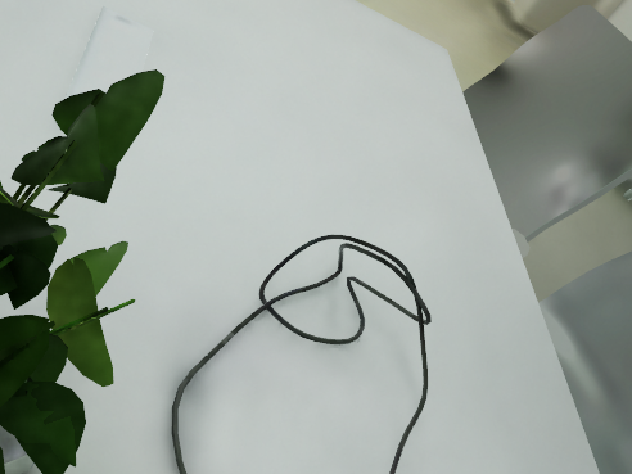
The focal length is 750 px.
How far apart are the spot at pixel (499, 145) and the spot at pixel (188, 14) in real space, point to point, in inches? The distance is about 36.6 inches.
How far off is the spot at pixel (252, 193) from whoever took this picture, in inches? The spot at pixel (252, 193) sits about 31.5 inches away.
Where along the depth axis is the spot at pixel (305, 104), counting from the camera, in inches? 39.8 inches or so.
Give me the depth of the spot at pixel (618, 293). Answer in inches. Estimated at 37.1 inches.
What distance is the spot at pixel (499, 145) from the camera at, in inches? Approximately 68.2 inches.
